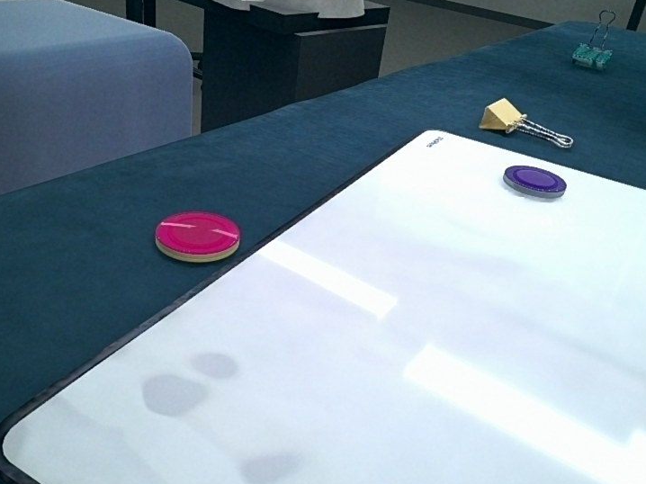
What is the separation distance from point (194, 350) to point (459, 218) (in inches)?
5.58

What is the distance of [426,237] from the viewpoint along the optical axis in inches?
9.86

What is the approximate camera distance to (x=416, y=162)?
321 mm

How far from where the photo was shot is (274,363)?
17.4cm

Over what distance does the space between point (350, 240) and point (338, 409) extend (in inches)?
3.58

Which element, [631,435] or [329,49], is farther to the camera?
[329,49]

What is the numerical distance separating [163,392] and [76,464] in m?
0.03

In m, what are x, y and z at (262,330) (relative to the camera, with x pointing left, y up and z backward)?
(0.018, -0.027, -0.186)

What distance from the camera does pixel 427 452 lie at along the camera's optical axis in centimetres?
15.3

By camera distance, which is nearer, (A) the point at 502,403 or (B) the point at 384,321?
(A) the point at 502,403

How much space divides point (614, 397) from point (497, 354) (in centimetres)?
3.5

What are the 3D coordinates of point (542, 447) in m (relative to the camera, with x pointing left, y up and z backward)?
(-0.057, -0.053, -0.159)

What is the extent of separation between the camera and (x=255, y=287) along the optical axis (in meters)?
0.20

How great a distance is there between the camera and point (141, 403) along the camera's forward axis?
155mm

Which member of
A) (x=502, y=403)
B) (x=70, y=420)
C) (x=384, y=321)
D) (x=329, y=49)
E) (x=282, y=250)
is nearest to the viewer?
(x=70, y=420)

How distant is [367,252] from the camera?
0.770 ft

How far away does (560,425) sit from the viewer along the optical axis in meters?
0.17
